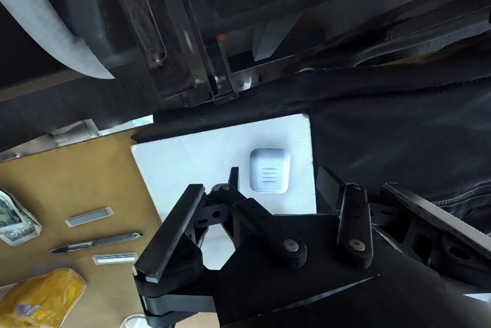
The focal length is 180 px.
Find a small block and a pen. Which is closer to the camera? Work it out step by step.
Small block: at (264, 175), depth ~ 18.7 cm
Pen: at (118, 238), depth ~ 25.7 cm
Depths: 18.7 < 25.7
Closer to the camera: small block
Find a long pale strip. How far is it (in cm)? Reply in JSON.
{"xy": [25, 5], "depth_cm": 6.4}
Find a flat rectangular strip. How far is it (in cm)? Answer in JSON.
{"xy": [115, 259], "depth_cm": 27.3}
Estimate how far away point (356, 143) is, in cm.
19.3
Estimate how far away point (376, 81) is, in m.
0.161
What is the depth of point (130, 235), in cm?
25.6
